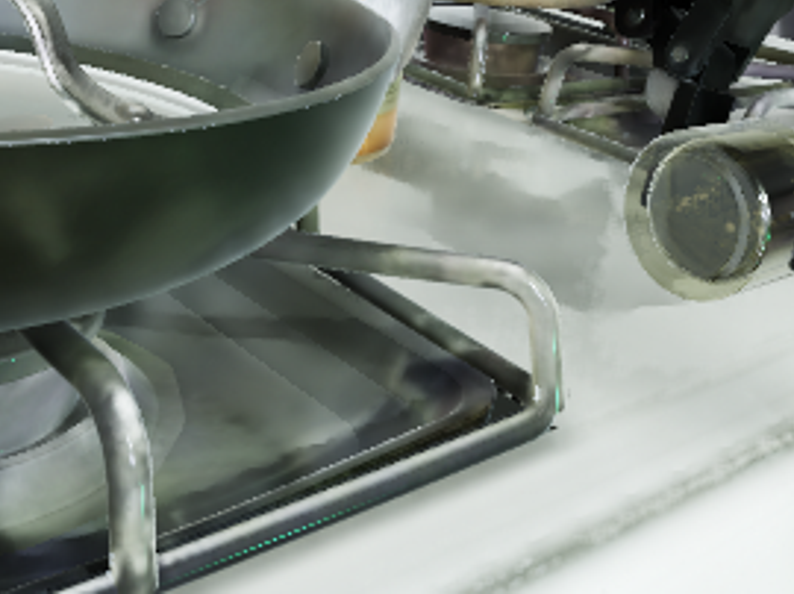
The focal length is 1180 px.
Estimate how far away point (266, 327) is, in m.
0.33
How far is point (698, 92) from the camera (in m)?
0.32
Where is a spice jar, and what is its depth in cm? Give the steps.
Position in the image: (736, 195)
Opposite edges: (745, 117), (745, 291)
Size in pixels = 291 - 117 = 174 px
Actual size ≈ 4.5 cm
Distance from the camera = focal length × actual size / size in pixels = 1180 × 4.5 / 174 = 30.5 cm
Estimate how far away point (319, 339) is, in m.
0.32
